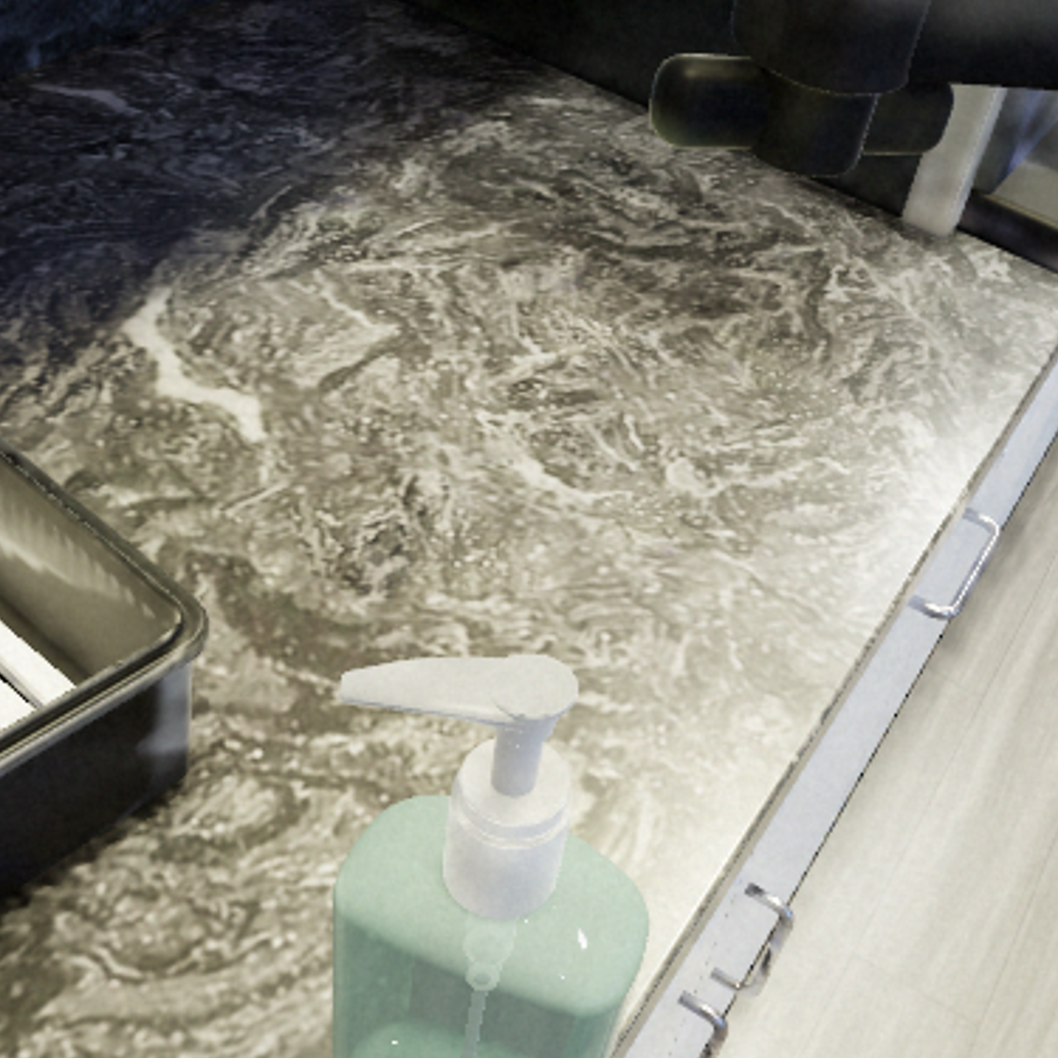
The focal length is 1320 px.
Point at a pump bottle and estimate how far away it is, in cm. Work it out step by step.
Pixel: (475, 1019)
Opposite edges: (332, 953), (614, 1047)
Size in pixels = √((614 − 332)² + (1047 − 953)²) = 297 px
Actual size ≈ 7.1 cm
Depth = focal length × actual size / size in pixels = 1320 × 7.1 / 297 = 31.6 cm
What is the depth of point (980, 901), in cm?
150.8
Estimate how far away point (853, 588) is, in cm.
59.7
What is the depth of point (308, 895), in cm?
44.0
